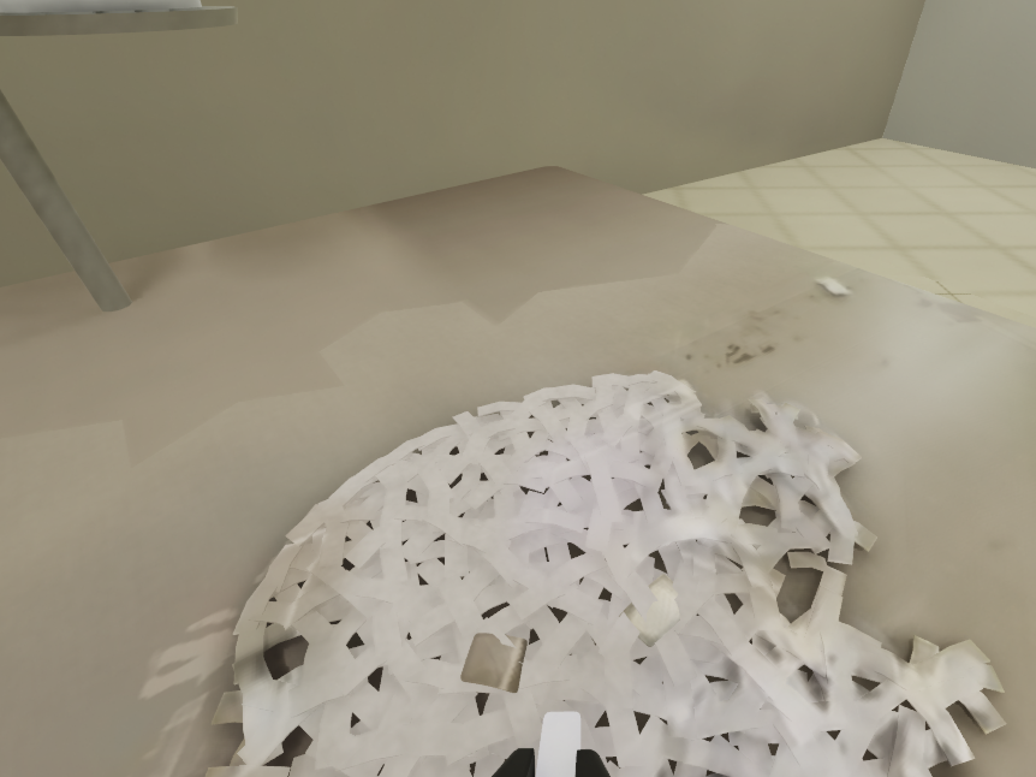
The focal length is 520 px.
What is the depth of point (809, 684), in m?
0.12
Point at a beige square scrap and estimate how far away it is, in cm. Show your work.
Position in the image: (484, 668)
Edge pixels: (467, 654), (521, 666)
Apparent size = sqrt((521 - 467)^2 + (666 - 654)^2) = 55 px
Physical size ≈ 1.3 cm
Depth = focal length * physical size / apparent size = 520 * 1.3 / 55 = 12.3 cm
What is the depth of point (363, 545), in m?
0.14
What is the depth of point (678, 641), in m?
0.12
